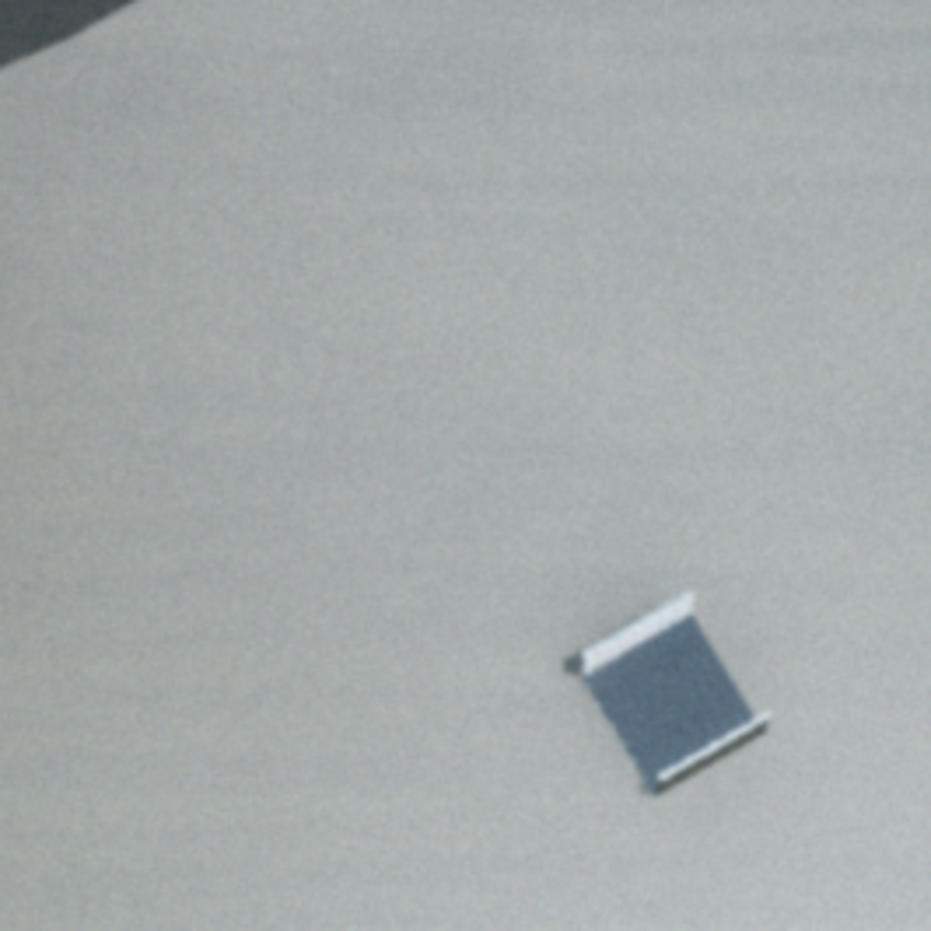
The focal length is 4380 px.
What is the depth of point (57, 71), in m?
0.37
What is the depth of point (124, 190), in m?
0.36
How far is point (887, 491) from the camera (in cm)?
35.9
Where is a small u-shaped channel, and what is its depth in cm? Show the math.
Location: (663, 719)
Edge pixels: (632, 623), (716, 762)
Span in the image = sqrt((716 - 632)^2 + (762 - 623)^2) = 162 px
Physical span ≈ 1.3 cm
Distance = focal length * physical span / span in the image = 4380 * 1.3 / 162 = 35.1 cm
